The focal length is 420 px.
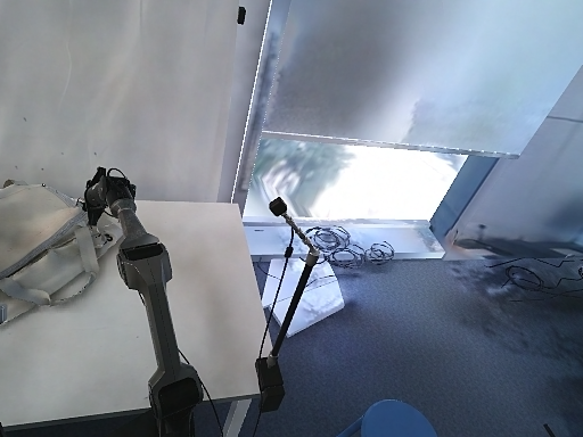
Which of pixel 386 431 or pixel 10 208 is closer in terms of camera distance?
pixel 10 208

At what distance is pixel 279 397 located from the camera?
3.437ft

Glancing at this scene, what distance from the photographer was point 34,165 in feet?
4.390

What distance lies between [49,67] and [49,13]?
0.148 metres

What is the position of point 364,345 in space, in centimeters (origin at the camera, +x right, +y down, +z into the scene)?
(37.9, 65.6, 217.9)

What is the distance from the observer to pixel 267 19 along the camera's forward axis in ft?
5.005

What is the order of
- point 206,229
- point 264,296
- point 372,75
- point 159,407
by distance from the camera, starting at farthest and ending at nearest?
point 264,296 > point 372,75 > point 206,229 > point 159,407

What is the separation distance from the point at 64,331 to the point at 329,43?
133.4 centimetres

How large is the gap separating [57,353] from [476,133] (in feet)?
6.668

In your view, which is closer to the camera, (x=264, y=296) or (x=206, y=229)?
(x=206, y=229)

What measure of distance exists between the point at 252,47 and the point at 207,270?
852mm

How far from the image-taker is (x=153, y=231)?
4.547ft

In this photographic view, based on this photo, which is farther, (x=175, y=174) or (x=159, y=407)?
(x=175, y=174)

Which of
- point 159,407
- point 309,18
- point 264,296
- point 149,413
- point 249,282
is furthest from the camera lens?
point 264,296

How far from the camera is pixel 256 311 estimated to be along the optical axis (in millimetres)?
1247

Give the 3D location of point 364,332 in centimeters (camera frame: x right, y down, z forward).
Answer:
(39.0, 60.8, 224.0)

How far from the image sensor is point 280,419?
5.854ft

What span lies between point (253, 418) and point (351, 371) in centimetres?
53.8

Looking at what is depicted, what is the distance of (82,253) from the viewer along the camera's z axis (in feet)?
3.906

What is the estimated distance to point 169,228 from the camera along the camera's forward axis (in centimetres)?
141.5

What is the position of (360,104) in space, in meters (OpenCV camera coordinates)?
(0.304, -0.504, 1.860)

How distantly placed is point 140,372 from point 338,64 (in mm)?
1332

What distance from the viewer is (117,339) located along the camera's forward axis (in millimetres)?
1075
